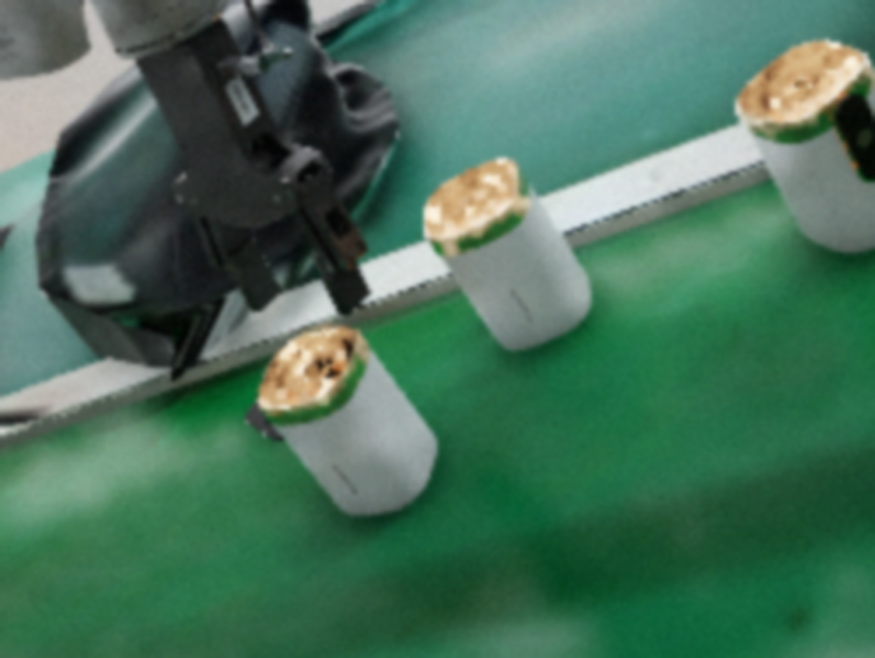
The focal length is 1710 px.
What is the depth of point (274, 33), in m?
1.02
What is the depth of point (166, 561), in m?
0.85
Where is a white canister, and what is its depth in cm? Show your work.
Position in the image: (512, 243)
Edges: (456, 175), (556, 336)
Apparent size = √((556 - 456)² + (336 - 175)²) = 190 px
True size ≈ 8.8 cm
Depth = focal length · true size / apparent size = 1710 · 8.8 / 190 = 79.2 cm
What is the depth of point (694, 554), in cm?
65.3
